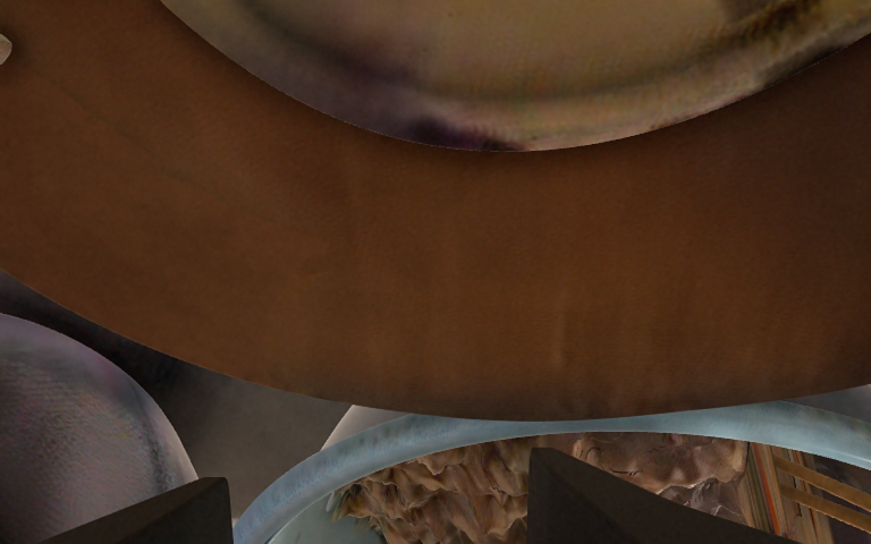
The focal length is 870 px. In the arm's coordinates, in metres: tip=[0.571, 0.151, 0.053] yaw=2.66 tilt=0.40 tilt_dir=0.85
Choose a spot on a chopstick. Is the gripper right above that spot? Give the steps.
Chopstick: pixel (831, 507)
Where the gripper would land: (457, 71)
Gap right in the picture ≈ 0.159 m
Gap up in the picture ≈ -0.226 m
Picture right, in the arm's axes = (cos(yaw), sin(yaw)) = (cos(2.66), sin(2.66)) = (-0.886, 0.463)
Picture up, in the arm's axes = (-sin(yaw), cos(yaw)) = (-0.463, -0.886)
Move = gap right × picture right + gap up × picture up = 0.159 × (-0.886, 0.463) + (-0.226) × (-0.463, -0.886) = (-0.036, 0.274) m
New position = tip + move = (0.571, 0.151) + (-0.036, 0.274) = (0.535, 0.425) m
Distance to move = √((-0.036)² + 0.274²) = 0.276 m
Lined up (within 0.02 m)? 0.276 ≥ 0.02, so no
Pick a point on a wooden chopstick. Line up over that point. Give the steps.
Wooden chopstick: pixel (845, 492)
Where the gripper would land: (457, 71)
Gap right in the picture ≈ 0.159 m
Gap up in the picture ≈ -0.211 m
Picture right, in the arm's axes = (cos(yaw), sin(yaw)) = (cos(2.66), sin(2.66)) = (-0.886, 0.463)
Picture up, in the arm's axes = (-sin(yaw), cos(yaw)) = (-0.463, -0.886)
Move = gap right × picture right + gap up × picture up = 0.159 × (-0.886, 0.463) + (-0.211) × (-0.463, -0.886) = (-0.043, 0.261) m
New position = tip + move = (0.571, 0.151) + (-0.043, 0.261) = (0.528, 0.412) m
Distance to move = √((-0.043)² + 0.261²) = 0.265 m
Lined up before moving (within 0.02 m)? 0.265 ≥ 0.02, so no
